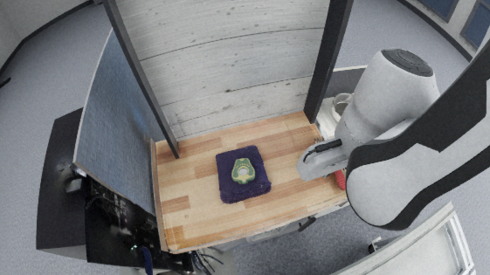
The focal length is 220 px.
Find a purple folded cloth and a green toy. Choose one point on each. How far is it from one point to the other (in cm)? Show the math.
Purple folded cloth: at (237, 192), depth ≈ 42.0 cm
Green toy: at (242, 167), depth ≈ 42.7 cm
Offset across the image ≈ 5.0 cm
Depth offset = 42.7 - 42.0 = 0.7 cm
Distance = √(offset across the image² + depth offset²) = √(5.0² + 0.7²) = 5.0 cm
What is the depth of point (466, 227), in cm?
75.9
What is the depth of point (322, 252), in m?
0.807
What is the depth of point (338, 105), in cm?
51.2
